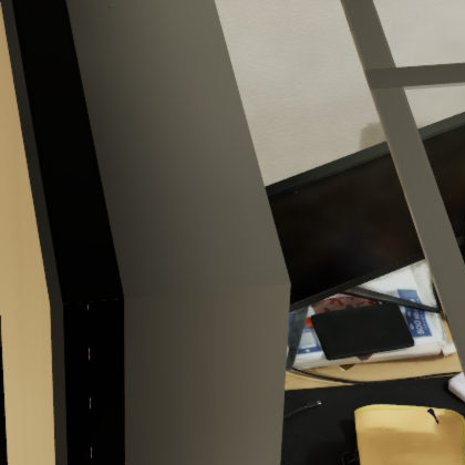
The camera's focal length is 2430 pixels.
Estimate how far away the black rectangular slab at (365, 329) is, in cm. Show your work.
Physical span ≈ 16.7 cm
Edge pixels: (317, 338), (406, 323)
Span in the image = sqrt((406 - 317)^2 + (338 - 323)^2) = 90 px
Depth = focal length * physical span / span in the image = 2430 * 16.7 / 90 = 450.9 cm
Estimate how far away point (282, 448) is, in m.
4.196
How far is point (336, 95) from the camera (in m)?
4.449
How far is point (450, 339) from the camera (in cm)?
443.7
